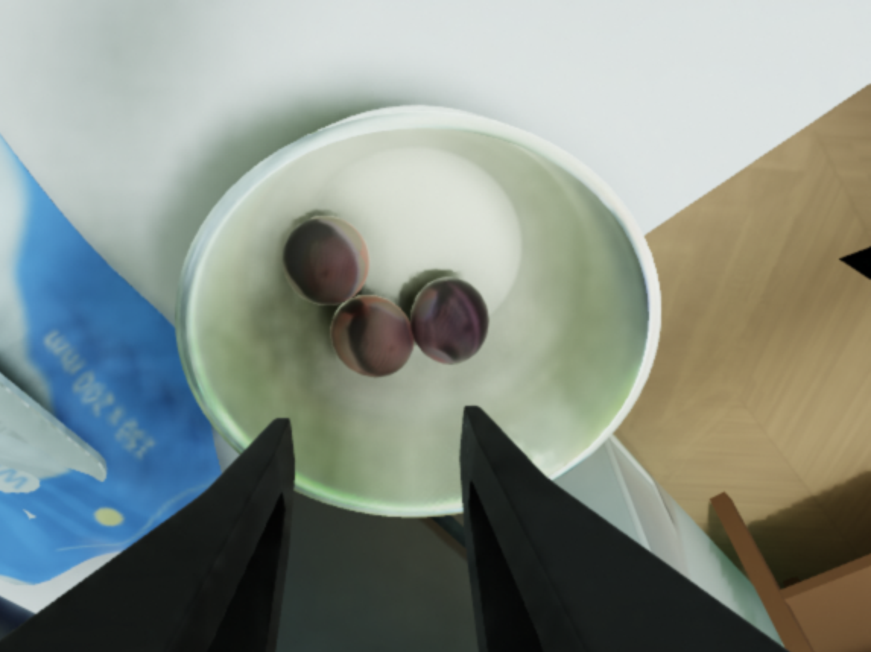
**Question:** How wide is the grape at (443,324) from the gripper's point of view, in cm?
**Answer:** Somewhere near 2.4cm.

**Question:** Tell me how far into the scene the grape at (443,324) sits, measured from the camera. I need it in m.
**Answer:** The depth is 0.195m.

